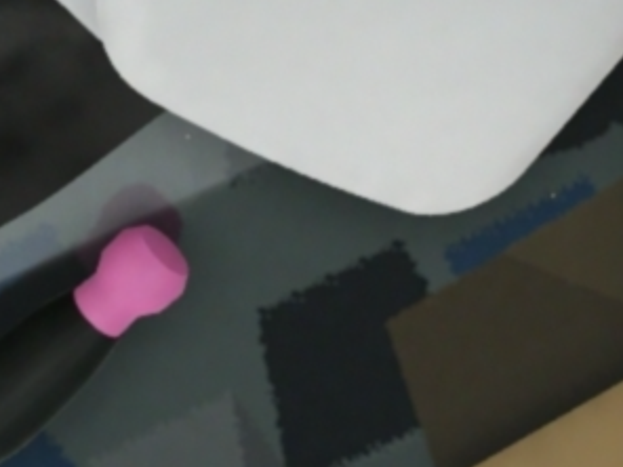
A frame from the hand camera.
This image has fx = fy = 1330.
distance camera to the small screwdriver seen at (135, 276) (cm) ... 17.7
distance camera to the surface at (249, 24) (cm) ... 15.5
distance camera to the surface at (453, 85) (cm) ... 16.6
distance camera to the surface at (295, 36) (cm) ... 15.8
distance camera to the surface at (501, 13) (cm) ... 16.1
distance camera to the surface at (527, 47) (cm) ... 16.5
